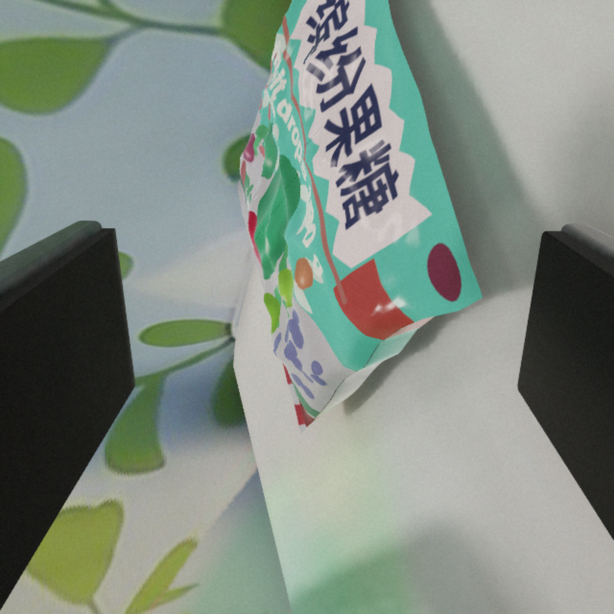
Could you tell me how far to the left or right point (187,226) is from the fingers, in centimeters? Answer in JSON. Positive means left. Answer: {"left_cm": 7.0}
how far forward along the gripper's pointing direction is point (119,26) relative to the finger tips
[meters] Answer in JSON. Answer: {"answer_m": 0.126}
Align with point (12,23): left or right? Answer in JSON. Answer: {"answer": "left"}
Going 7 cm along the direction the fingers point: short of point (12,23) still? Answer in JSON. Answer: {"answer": true}
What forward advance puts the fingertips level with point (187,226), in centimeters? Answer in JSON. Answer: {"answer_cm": 20.0}
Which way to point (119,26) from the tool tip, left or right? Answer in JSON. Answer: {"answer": "left"}
